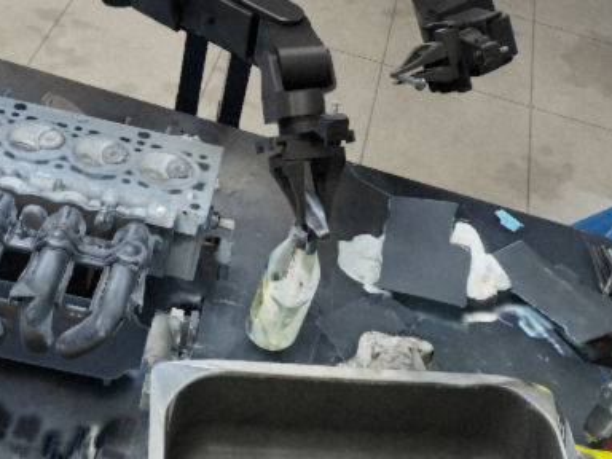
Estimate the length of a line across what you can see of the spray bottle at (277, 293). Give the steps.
Physical size: about 6.8 cm
Opposite edges: (258, 287), (308, 304)
Size in pixels = sqrt((308 - 258)^2 + (304 - 287)^2) = 53 px
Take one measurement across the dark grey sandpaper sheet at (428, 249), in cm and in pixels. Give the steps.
Physical size: about 13.3 cm
Opposite edges: (384, 242), (469, 257)
Size in pixels = sqrt((469 - 384)^2 + (257 - 242)^2) = 86 px
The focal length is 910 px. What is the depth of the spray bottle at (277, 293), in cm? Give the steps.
Depth = focal length * physical size / size in pixels = 910 * 6.8 / 53 = 116.8 cm
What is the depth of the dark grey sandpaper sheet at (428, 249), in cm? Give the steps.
Depth = focal length * physical size / size in pixels = 910 * 13.3 / 86 = 140.7 cm
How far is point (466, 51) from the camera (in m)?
1.27
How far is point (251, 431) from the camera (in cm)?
113.2
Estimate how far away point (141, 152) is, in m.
1.19
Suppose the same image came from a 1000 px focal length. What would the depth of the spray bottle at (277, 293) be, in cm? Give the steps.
Depth = focal length * physical size / size in pixels = 1000 * 6.8 / 53 = 128.3 cm
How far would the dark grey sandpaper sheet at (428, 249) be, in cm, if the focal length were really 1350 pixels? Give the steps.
Depth = focal length * physical size / size in pixels = 1350 * 13.3 / 86 = 208.8 cm
